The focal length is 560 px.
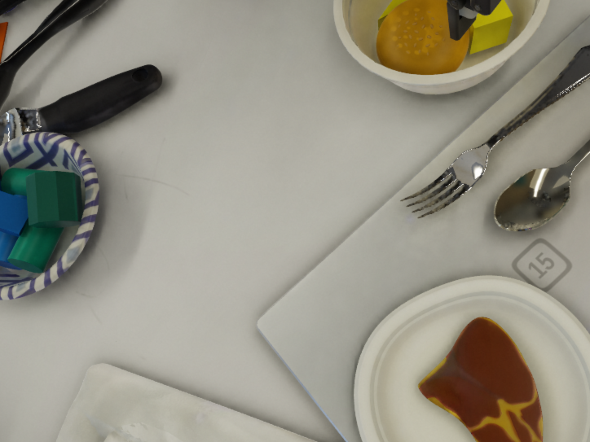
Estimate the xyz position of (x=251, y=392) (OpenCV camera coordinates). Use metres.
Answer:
(-0.032, 0.127, 0.414)

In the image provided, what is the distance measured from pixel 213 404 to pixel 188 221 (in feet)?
0.498

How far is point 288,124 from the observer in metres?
0.477

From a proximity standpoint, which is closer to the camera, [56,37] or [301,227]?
[301,227]

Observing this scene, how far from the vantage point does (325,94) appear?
1.559 feet

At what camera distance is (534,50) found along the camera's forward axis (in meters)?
0.429

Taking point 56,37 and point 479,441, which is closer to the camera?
point 479,441

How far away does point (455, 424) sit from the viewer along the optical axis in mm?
344

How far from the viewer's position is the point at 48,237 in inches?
18.94

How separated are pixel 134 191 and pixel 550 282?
0.347m

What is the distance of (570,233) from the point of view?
1.185ft

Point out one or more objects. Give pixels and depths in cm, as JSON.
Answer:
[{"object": "black handled utensil", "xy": [125, 86], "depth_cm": 51.6}, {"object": "green cylinder", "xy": [30, 252], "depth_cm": 47.0}, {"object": "toy steak", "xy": [497, 409], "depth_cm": 32.9}, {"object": "silver utensil", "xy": [533, 194], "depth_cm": 37.4}]

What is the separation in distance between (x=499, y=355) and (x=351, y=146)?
0.199 meters

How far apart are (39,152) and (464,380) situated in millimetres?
409

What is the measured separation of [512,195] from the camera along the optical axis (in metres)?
0.372

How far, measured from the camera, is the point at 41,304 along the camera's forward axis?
0.497m

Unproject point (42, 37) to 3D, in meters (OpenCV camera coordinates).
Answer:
(-0.244, -0.179, 0.567)

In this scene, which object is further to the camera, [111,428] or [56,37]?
[56,37]
